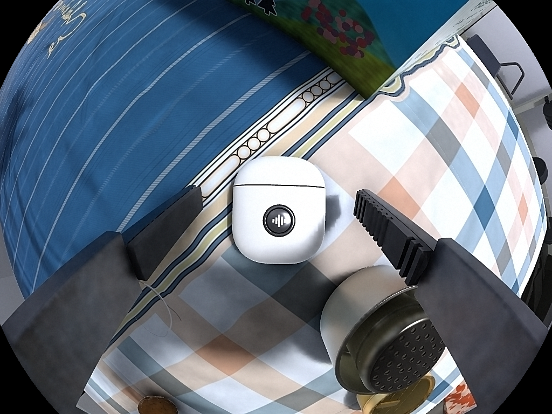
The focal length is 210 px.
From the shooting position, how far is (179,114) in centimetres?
11.7

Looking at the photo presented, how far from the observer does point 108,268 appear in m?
0.035

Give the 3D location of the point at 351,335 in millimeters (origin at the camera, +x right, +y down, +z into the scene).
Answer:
(33, 56, 74)

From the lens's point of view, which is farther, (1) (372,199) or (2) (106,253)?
(1) (372,199)

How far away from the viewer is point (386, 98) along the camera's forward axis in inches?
4.61

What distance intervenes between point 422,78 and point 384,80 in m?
0.074

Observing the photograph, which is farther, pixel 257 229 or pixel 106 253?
pixel 257 229

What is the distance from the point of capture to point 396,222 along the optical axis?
60 millimetres

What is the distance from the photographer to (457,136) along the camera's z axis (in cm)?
11.7

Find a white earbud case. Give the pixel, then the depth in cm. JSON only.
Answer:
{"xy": [271, 228], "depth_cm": 9.5}

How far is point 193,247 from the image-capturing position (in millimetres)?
115

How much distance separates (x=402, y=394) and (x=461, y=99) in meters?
0.254

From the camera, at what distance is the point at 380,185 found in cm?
11.6

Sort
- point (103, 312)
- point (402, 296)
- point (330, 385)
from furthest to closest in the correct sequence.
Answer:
point (330, 385)
point (402, 296)
point (103, 312)

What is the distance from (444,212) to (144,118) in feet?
0.747

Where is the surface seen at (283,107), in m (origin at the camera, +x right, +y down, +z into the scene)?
(0.004, -0.061, 0.117)

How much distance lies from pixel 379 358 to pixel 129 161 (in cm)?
18.2

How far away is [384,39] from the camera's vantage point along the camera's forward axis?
0.222ft
